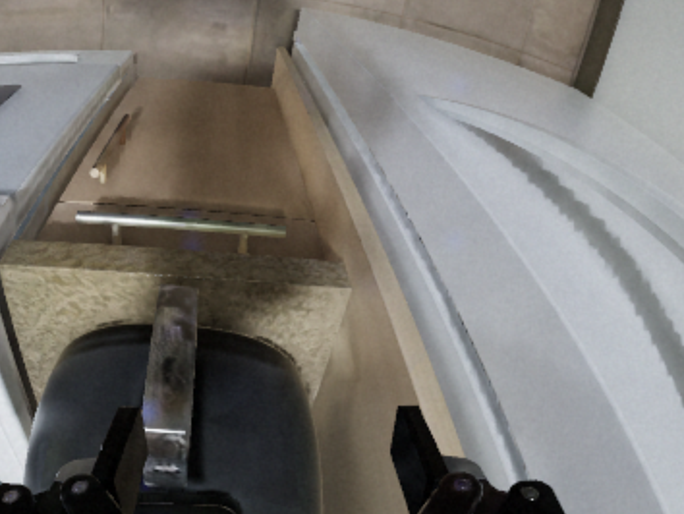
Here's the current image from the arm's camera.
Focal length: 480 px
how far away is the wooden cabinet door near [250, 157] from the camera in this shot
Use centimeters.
about 68.4 centimetres
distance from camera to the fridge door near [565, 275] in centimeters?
about 23.9 centimetres
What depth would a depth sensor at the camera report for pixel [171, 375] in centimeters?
about 26.6 centimetres
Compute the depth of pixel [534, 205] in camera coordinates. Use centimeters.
about 30.7 centimetres
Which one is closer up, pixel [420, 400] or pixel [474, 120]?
pixel [420, 400]
